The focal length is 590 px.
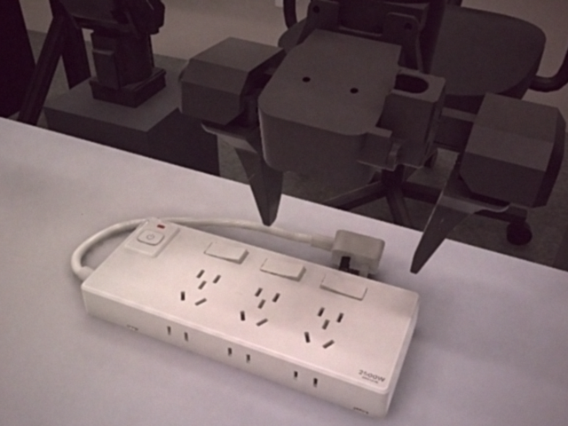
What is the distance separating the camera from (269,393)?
0.356 metres

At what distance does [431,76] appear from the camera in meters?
0.218

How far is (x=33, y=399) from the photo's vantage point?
0.350 meters

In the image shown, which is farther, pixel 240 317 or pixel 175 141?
pixel 175 141

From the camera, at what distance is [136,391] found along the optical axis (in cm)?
35.5

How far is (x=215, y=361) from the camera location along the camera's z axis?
0.374 m

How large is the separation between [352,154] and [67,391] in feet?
0.795

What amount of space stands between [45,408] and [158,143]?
34.8cm

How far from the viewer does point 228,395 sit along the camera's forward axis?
354mm

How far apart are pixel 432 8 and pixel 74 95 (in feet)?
1.723

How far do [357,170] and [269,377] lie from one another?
18.0cm

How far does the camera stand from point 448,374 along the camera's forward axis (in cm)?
36.9

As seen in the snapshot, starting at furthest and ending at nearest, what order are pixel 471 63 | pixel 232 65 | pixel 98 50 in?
pixel 471 63, pixel 98 50, pixel 232 65

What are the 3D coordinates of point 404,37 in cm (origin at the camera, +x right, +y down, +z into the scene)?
(4.9, -7.2, 24.4)

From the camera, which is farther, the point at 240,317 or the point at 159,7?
the point at 159,7

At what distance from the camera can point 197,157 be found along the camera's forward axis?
2.381ft

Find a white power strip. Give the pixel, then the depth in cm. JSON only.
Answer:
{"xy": [157, 272], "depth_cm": 40.3}

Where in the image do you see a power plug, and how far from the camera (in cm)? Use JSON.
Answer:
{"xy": [354, 253], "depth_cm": 41.2}

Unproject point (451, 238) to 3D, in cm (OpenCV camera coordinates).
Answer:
(40.5, 6.1, 144.6)
